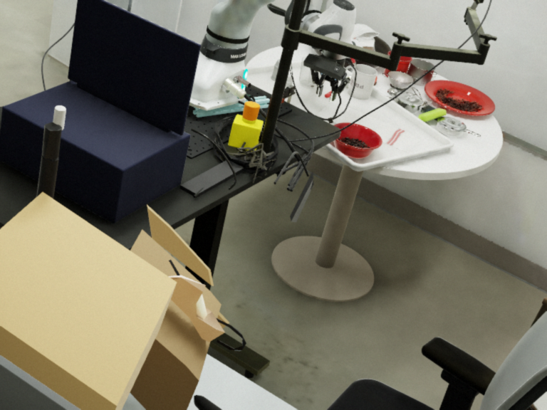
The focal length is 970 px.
3D distance between the large red plate seen at (477,95) and the white tray seen at (426,135): 0.46 m
lens-to-point at (503,393) distance: 2.11 m
Euclidean distance the point at (275,169) to the point at (443,249): 1.75 m
depth of the white tray seen at (426,135): 3.17 m
